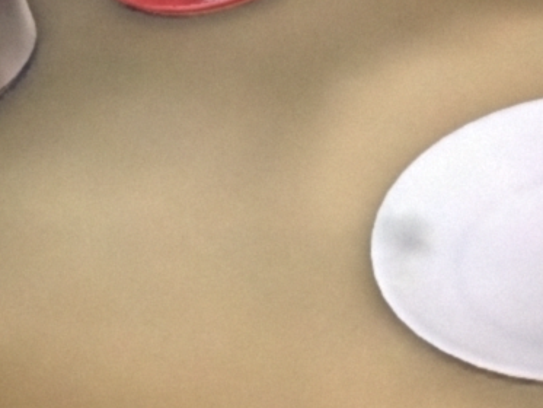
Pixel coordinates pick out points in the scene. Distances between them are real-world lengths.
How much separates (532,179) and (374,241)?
4.6cm

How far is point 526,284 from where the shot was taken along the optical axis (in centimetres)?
33.8

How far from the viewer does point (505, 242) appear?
0.350 meters

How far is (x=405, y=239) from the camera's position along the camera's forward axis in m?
0.347

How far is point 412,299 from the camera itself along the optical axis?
33.0 centimetres

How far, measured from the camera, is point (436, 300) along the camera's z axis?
0.333 metres

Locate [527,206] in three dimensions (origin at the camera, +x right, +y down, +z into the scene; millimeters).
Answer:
(61, 0, 358)

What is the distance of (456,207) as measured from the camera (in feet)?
1.175

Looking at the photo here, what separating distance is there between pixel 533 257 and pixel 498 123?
40 mm

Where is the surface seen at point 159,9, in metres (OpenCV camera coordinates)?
(-0.035, -0.061, 0.465)

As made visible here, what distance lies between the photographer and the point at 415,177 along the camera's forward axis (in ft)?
1.180

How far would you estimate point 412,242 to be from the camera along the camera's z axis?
1.140 feet

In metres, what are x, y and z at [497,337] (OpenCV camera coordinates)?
(0.048, 0.029, 0.324)

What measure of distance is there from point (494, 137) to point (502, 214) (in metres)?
0.021

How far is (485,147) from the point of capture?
366 mm
